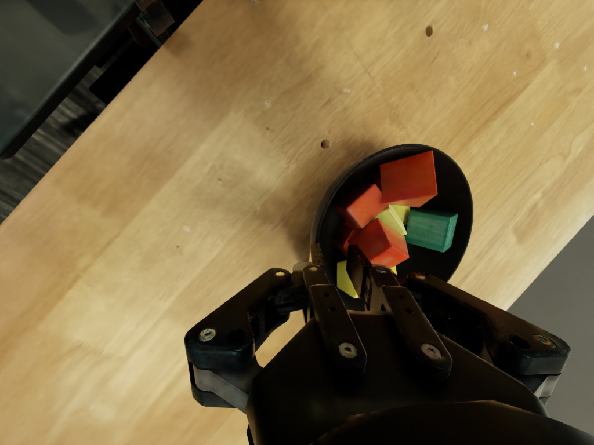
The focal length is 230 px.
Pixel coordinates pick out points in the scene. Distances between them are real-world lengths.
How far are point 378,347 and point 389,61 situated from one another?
10.58 inches

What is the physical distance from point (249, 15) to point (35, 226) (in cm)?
24.9

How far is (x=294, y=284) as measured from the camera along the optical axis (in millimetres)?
118

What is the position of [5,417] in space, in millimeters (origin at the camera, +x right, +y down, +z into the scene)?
(-280, 188, 217)

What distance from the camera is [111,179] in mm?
192

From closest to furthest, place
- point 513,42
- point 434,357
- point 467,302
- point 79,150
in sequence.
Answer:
point 434,357 < point 467,302 < point 79,150 < point 513,42

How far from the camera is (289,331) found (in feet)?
0.931

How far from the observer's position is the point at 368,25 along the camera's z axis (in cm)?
21.8

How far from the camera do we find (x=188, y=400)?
10.56 inches

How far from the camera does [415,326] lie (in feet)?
0.256

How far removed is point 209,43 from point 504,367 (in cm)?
26.9

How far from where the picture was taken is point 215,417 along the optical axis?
28.6 cm

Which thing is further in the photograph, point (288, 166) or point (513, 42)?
point (513, 42)

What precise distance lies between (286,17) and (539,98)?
348 millimetres

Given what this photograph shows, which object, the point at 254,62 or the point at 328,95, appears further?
the point at 328,95

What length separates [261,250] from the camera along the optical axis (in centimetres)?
24.6

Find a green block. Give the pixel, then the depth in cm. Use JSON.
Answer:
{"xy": [428, 229], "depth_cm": 23.7}

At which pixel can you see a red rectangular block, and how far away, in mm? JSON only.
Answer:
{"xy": [363, 203], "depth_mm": 217}

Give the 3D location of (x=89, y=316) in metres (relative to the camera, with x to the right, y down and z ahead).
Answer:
(-0.198, 0.089, 0.214)
